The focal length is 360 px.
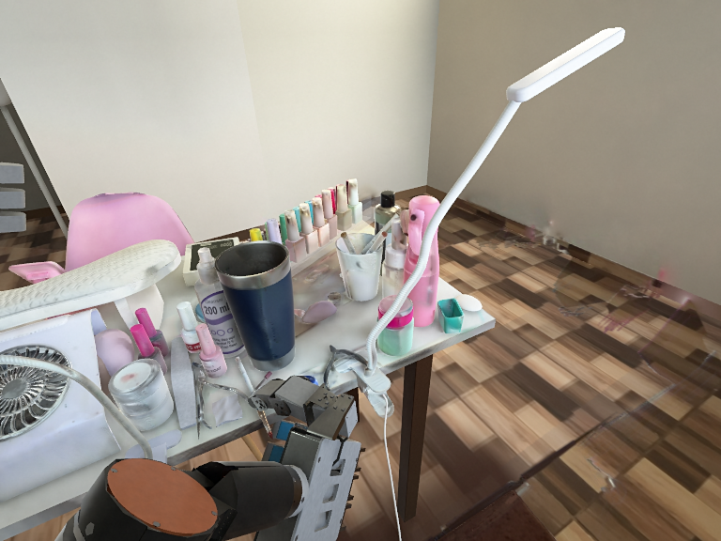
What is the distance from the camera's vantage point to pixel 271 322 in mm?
464

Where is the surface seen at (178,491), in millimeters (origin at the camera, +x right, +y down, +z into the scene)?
(-105, 128, 211)

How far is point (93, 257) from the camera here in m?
1.056

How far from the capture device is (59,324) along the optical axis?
1.502 ft

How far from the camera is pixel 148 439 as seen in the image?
17.11 inches

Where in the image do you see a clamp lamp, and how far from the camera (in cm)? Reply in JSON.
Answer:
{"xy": [570, 64], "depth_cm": 39.2}

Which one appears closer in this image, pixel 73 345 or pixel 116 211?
pixel 73 345

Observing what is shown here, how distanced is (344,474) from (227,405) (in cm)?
17.5

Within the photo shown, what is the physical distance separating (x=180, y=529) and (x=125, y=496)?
3.2cm

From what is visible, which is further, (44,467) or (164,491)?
(44,467)

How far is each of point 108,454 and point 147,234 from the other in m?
0.848

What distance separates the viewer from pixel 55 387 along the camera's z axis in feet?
1.398

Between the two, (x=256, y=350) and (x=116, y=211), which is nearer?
(x=256, y=350)

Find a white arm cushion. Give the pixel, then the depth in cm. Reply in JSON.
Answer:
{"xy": [152, 261], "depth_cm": 56.3}

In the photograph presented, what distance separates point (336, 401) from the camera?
1.216 ft

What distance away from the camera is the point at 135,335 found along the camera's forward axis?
18.70 inches

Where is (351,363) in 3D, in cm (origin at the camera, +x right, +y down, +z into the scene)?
(-1.3, 13.4, 52.2)

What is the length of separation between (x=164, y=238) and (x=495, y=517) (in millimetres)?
1271

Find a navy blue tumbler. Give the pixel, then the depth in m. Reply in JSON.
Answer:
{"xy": [267, 275], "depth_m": 0.425}

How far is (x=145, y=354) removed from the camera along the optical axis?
0.492 meters
